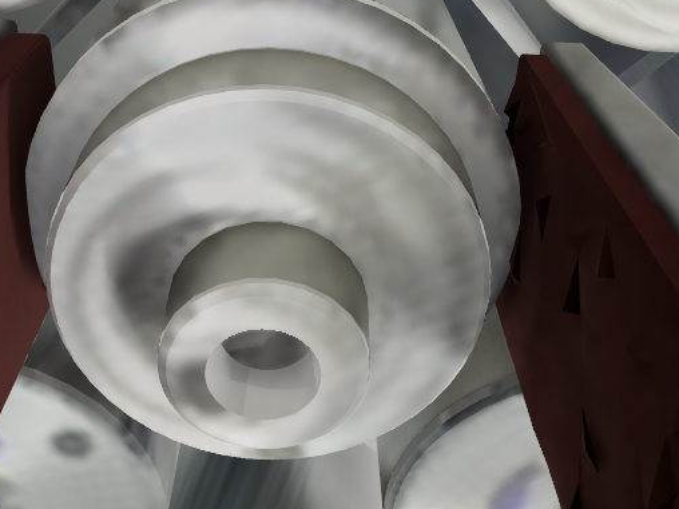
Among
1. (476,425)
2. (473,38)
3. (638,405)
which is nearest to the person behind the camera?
(638,405)

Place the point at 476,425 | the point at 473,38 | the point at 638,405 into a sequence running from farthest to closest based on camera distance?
the point at 473,38, the point at 476,425, the point at 638,405

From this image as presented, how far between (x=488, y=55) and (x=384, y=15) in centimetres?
6.0

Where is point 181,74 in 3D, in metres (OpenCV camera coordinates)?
(-0.010, -0.012, 0.057)

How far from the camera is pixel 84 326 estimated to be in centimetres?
6.1

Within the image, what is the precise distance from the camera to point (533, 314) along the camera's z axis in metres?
0.063

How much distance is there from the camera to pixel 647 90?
11.6 cm

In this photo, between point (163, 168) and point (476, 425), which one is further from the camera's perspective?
point (476, 425)

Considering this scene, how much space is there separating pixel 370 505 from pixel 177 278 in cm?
6.9

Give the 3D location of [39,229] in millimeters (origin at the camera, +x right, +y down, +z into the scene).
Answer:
(-23, -2, 66)

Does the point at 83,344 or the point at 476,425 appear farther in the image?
the point at 476,425

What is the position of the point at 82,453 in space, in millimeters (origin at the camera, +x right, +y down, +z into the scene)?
(-25, 19, 83)

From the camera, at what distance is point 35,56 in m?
0.066

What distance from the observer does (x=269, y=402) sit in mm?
57

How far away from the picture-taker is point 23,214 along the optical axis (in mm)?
65

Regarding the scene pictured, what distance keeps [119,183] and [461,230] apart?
0.89 inches

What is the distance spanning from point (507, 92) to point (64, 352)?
5.9cm

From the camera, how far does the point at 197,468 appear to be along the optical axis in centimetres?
11.4

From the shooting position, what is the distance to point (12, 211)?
0.062 meters

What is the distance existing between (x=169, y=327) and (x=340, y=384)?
11 millimetres

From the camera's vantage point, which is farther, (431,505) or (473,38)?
(473,38)

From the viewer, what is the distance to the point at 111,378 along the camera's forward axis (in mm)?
63
